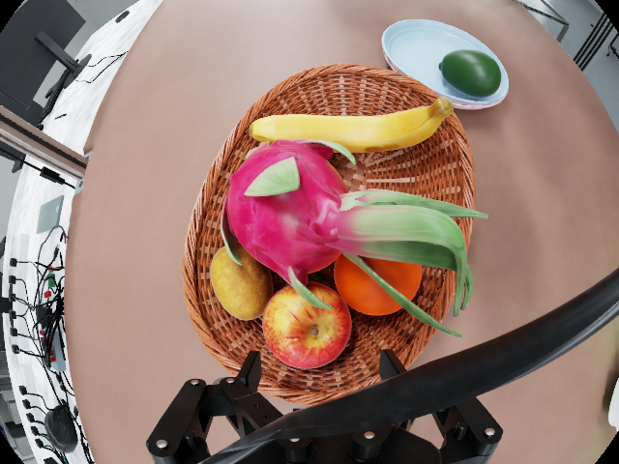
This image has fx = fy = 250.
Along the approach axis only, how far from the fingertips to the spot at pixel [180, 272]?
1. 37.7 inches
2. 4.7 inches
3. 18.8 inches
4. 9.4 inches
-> 2
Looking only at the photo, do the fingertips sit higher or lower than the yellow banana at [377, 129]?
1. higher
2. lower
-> 2
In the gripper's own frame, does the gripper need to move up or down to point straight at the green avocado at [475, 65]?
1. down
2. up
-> 2
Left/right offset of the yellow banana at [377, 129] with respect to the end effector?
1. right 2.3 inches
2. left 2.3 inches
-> 1
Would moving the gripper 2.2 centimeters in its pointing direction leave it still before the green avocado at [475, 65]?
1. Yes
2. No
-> 1
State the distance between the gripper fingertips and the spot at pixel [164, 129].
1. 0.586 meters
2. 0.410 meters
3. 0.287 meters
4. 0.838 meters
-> 2
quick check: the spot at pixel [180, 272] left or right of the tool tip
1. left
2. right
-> 1
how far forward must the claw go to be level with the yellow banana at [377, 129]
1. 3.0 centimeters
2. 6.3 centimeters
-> 2
